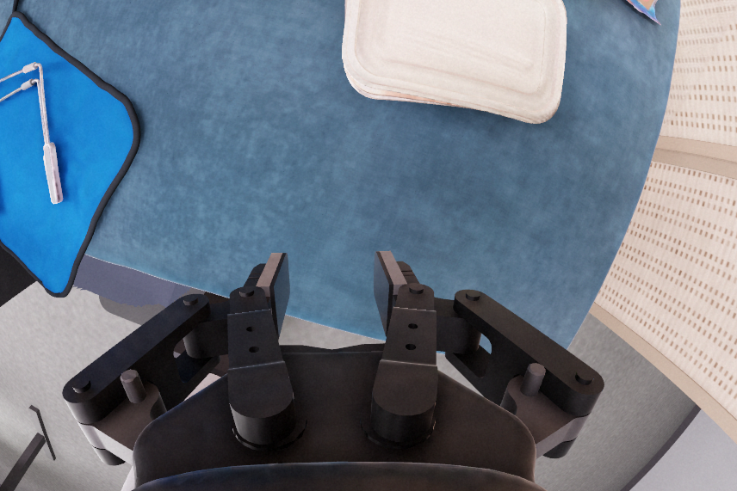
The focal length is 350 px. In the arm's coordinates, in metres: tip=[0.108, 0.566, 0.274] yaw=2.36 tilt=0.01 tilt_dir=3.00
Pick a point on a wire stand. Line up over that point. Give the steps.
Wire stand: pixel (57, 195)
Going straight down, the gripper lands at: (328, 193)
Gap right in the image ≈ -0.308 m
Gap up in the image ≈ 0.022 m
Image right, in the arm's axes = (cos(yaw), sin(yaw)) = (cos(2.36), sin(2.36)) = (-0.710, 0.704)
Image up, in the arm's axes = (-sin(yaw), cos(yaw)) = (-0.704, -0.710)
Move = gap right * image right + gap up * image up = -0.308 * (-0.710, 0.704) + 0.022 * (-0.704, -0.710) = (0.203, -0.232) m
New position = tip + move = (0.108, 0.566) + (0.203, -0.232) = (0.311, 0.334) m
Length of the move = sqrt(0.203^2 + (-0.232)^2) = 0.308 m
Already lined up (within 0.02 m)? 0.308 >= 0.02, so no
